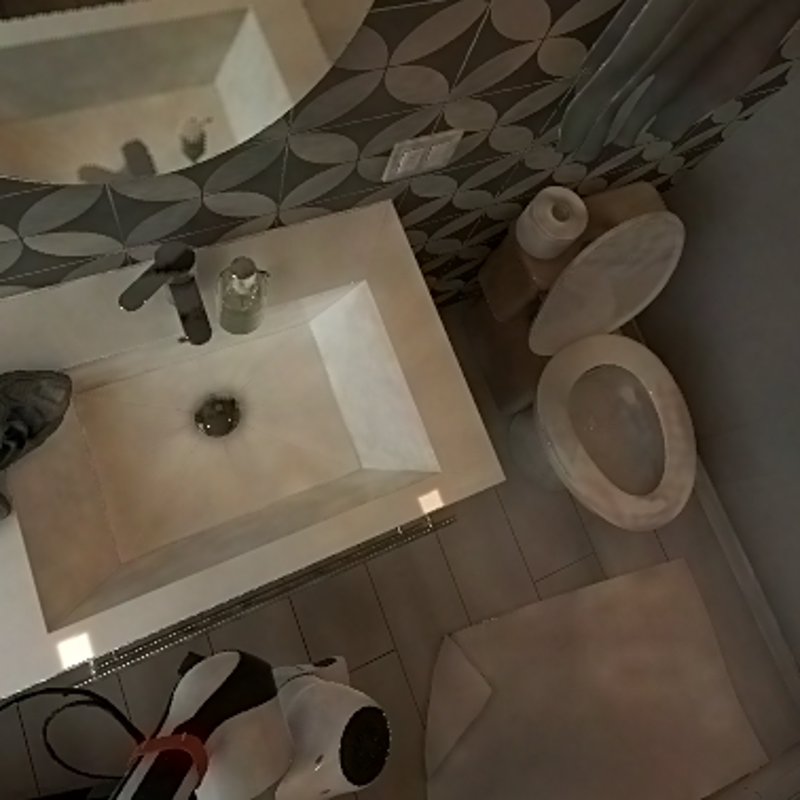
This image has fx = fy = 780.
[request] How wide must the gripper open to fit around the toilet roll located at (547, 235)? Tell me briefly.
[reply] Maybe 15.1 cm.
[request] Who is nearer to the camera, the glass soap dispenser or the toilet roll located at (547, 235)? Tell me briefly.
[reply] the glass soap dispenser
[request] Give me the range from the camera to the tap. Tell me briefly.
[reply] 106.3 cm.
